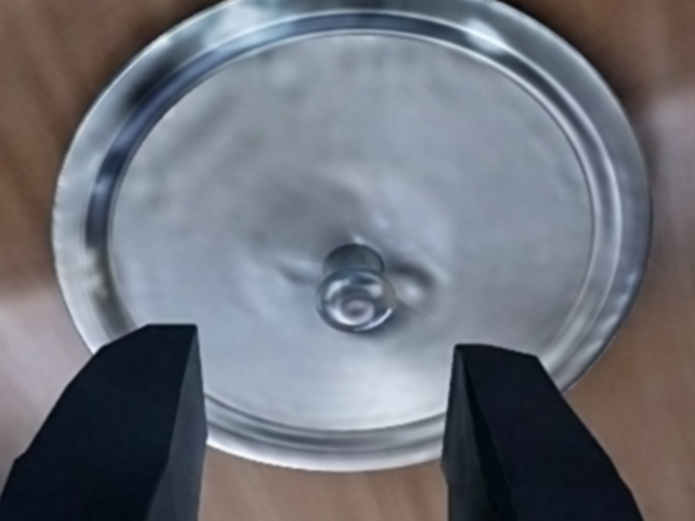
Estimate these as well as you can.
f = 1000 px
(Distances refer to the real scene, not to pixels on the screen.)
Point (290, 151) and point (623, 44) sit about 2.1 inches from each other.
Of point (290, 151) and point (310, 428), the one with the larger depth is point (310, 428).
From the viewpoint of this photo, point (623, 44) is 5.9 inches away.
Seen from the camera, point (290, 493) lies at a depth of 8.0 inches.
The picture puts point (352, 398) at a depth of 7.2 inches.
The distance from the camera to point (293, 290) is 6.6 inches.
